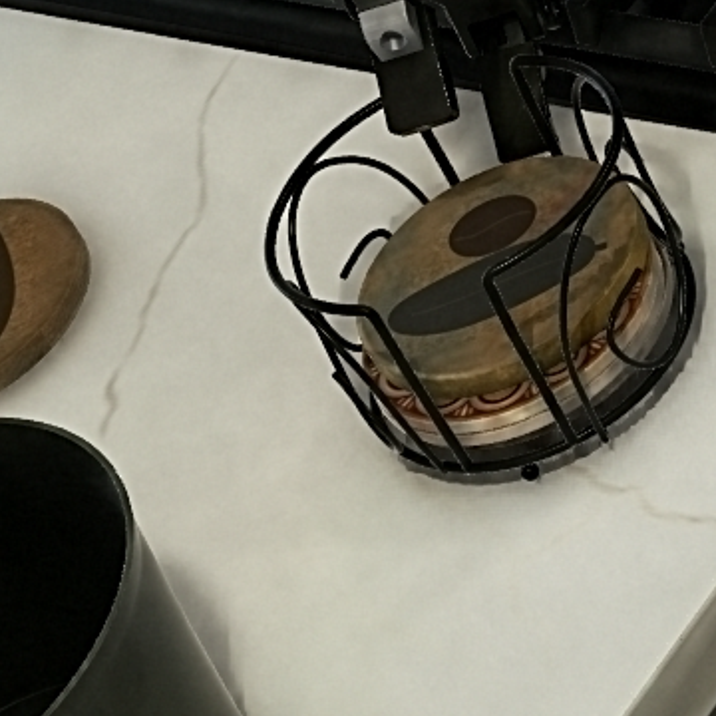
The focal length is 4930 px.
> Camera distance of the wire coaster basket located at column 317, row 309 in feet? Leave out the unit.
5.0
> What depth would a depth sensor at the camera report for the point at column 414, row 315 in feet? Leave out the unit.
5.1
> How far away does the point at column 22, row 703 sit from the point where this was shot in feet? Leave out the unit.
5.2
> What's the depth to the point at column 593, row 681 in feet? Leave out the unit.
4.8
> depth of the point at column 633, row 360
In feet, please. Leave out the unit.
5.0
> What depth does the camera see the point at column 225, row 305 at in feet? Leave out the unit.
5.5
> If you stretched a string from the point at column 633, row 34 straight to the wire coaster basket located at column 317, row 309, how long would it be in feet? Leave out the unit.
0.6
> Tell me the distance from the viewpoint to the point at column 683, row 639. In feet, please. Leave out the unit.
4.8
